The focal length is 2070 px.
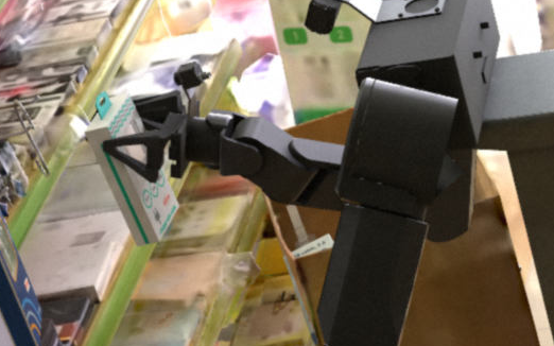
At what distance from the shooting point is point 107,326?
3245 mm

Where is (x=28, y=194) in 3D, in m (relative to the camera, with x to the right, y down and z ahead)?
(-0.365, 0.032, 3.038)

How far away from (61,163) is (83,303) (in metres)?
0.236

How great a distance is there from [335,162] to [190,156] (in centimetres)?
18.4

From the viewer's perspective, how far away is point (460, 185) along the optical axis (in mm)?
2731

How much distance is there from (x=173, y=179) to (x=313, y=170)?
1.028 meters

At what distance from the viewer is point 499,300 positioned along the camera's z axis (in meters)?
3.052

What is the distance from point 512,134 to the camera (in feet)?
7.607

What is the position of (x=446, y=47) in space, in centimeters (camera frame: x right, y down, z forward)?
(18.3, -13.6, 224.3)

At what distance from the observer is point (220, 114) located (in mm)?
2629

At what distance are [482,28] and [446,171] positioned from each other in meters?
0.392

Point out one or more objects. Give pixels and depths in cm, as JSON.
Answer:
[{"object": "earphone box", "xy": [9, 269], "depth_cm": 249.4}]

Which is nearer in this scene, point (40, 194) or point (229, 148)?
point (229, 148)

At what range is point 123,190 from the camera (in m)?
2.632

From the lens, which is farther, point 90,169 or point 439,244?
point 90,169

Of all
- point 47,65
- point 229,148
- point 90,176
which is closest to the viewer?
point 229,148

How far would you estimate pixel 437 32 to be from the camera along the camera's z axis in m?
2.279

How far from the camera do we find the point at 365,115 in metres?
2.188
